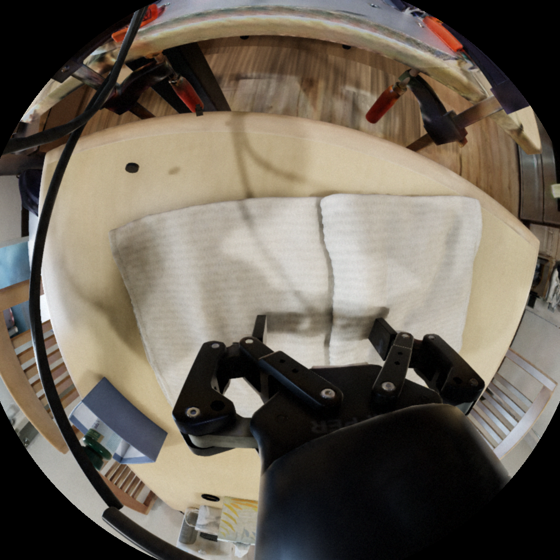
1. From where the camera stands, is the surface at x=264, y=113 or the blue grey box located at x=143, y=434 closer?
The surface at x=264, y=113.
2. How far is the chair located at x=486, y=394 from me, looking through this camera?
44.7cm.
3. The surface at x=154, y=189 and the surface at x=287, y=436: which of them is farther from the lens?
The surface at x=154, y=189.
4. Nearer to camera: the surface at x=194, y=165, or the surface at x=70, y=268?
The surface at x=194, y=165.
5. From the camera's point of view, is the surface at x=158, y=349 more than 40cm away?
No.
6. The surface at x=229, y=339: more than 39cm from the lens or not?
No.
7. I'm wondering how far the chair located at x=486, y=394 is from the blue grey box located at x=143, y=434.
105.8cm.
